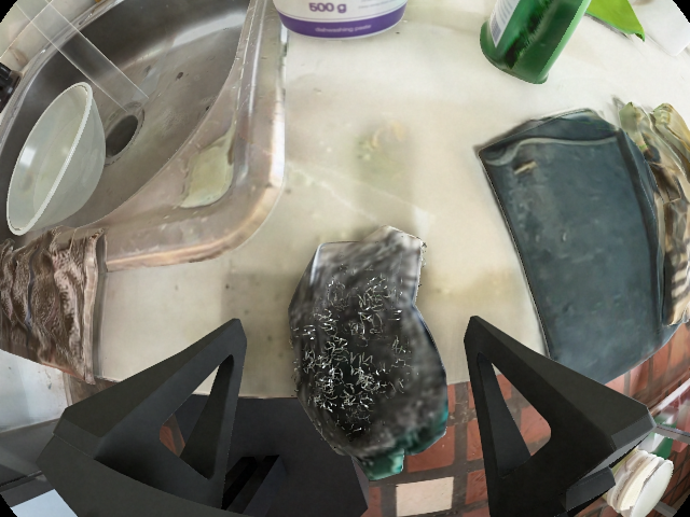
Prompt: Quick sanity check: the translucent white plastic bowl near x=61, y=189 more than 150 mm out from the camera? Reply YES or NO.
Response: YES.

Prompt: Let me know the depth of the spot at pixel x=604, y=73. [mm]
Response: 142

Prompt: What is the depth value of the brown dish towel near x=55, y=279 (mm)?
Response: 127

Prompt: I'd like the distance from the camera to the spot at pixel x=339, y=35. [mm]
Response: 147

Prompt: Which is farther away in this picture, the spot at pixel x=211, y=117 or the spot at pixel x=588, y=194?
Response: spot at pixel x=211, y=117

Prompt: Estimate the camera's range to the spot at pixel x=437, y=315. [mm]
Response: 122

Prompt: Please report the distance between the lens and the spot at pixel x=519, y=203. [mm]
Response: 125

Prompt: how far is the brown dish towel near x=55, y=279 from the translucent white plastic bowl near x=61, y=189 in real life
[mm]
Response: 189

